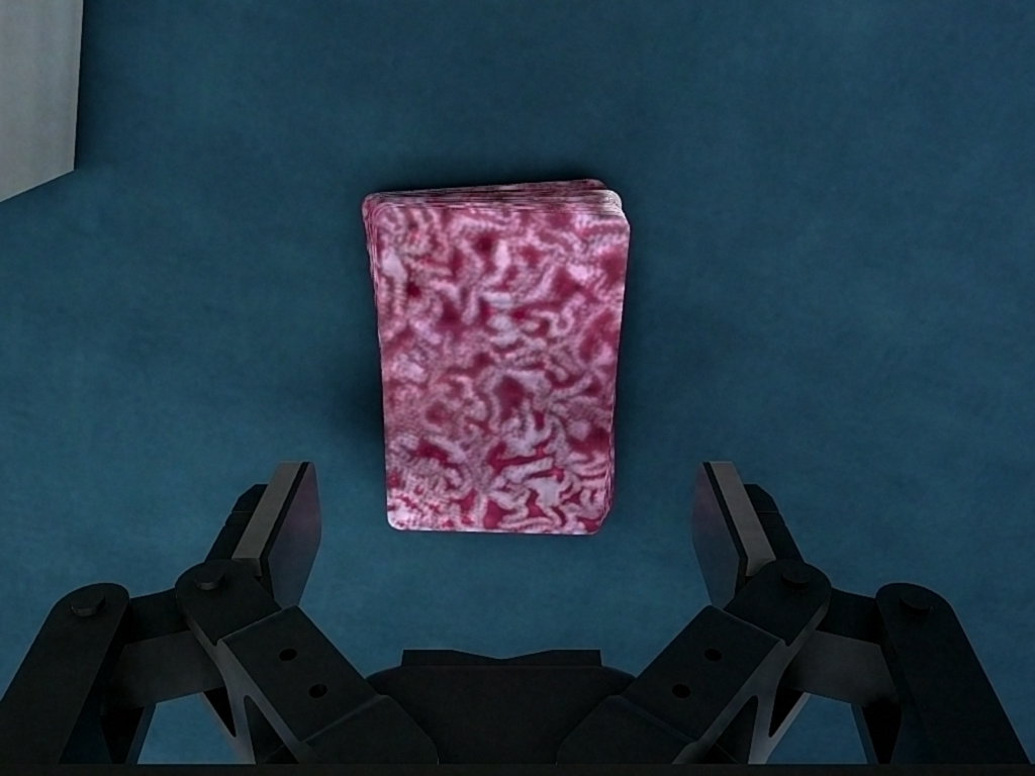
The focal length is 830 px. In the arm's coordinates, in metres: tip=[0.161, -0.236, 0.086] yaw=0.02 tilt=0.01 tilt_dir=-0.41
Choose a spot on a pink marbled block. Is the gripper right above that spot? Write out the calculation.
Pink marbled block: at (462, 372)
Where the gripper would land: (507, 441)
Error right in the picture ≈ -0.012 m
Error up in the picture ≈ 0.019 m
Picture right, in the arm's axes = (cos(yaw), sin(yaw)) = (cos(0.02), sin(0.02)) = (1.000, 0.020)
Picture up, in the arm's axes = (-sin(yaw), cos(yaw)) = (-0.020, 1.000)
Move = error right × picture right + error up × picture up = -0.012 × (1.000, 0.020) + 0.019 × (-0.020, 1.000) = (-0.012, 0.019) m
Goal = tip + move = (0.161, -0.236) + (-0.012, 0.019) = (0.149, -0.217) m
Length of the move = √((-0.012)² + 0.019²) = 0.022 m
Lined up (within 0.02 m)? 0.022 ≥ 0.02, so no
